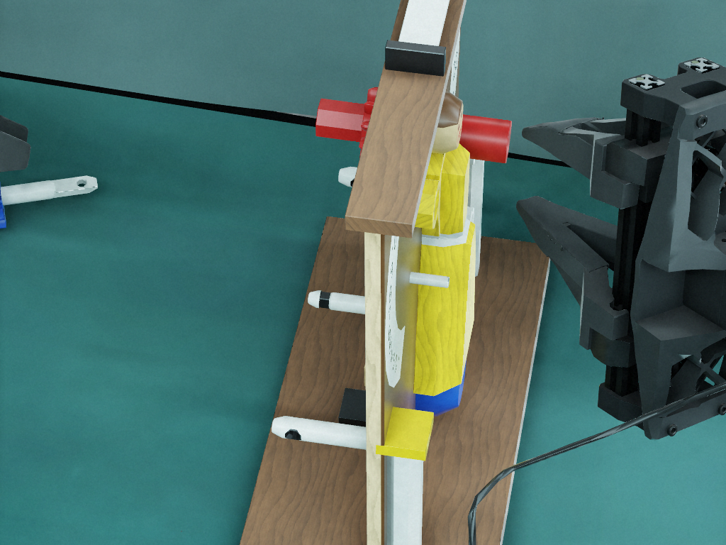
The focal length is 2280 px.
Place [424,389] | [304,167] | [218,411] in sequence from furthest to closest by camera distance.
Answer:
[304,167] → [218,411] → [424,389]

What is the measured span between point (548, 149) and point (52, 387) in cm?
32.8

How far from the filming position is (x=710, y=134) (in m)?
0.884

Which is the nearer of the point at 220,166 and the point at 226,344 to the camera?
the point at 226,344

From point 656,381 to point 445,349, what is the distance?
0.165 meters

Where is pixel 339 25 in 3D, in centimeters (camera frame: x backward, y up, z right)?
(-124.5, 13.5, -1.3)

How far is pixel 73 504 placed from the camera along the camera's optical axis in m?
1.109

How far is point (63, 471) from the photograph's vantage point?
3.683 ft

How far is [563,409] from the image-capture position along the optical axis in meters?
1.147

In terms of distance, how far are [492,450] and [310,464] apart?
88 millimetres

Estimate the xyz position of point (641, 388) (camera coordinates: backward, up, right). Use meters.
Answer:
(-0.926, -0.047, 0.113)

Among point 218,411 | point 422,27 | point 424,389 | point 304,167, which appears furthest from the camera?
point 304,167

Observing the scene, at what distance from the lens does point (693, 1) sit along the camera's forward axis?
1174 millimetres

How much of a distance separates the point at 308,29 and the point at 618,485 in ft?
1.032

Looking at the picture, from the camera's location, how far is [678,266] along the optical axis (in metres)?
0.878

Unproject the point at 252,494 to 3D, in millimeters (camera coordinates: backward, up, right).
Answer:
(-1113, -108, -54)

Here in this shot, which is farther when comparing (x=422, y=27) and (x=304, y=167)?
(x=304, y=167)

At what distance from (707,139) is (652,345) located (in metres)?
0.084

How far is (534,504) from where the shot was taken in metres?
1.107

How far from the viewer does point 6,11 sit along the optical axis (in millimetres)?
1293

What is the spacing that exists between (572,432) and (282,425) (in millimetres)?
184

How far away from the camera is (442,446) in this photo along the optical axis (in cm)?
110.6

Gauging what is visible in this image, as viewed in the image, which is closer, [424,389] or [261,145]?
[424,389]
